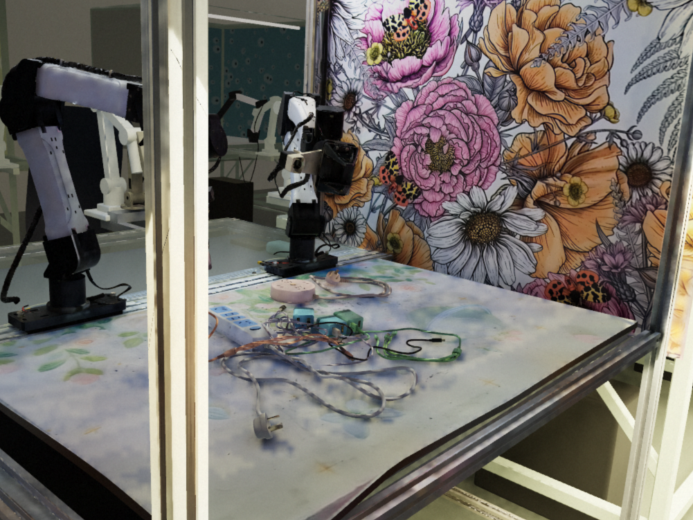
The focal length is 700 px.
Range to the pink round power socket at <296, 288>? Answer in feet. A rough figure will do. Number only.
5
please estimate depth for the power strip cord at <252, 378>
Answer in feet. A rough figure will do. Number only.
3
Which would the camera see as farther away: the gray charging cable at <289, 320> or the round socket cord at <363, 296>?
round socket cord
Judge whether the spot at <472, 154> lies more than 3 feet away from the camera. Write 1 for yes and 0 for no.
1
